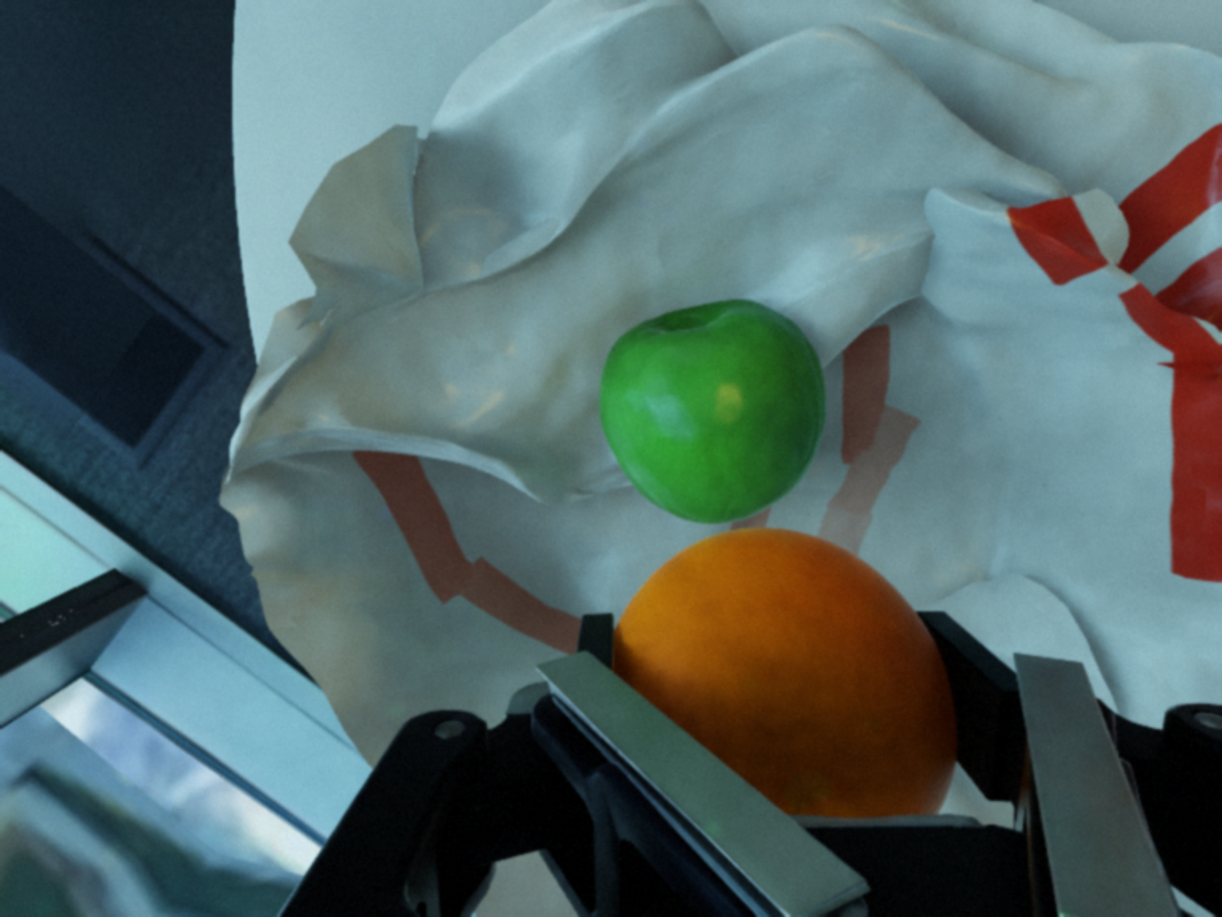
I'm curious how wide the green apple is. (Unit: cm)
Around 7.3 cm
Compute the depth of the green apple in camera coordinates. (Unit: cm)
Around 21.3 cm
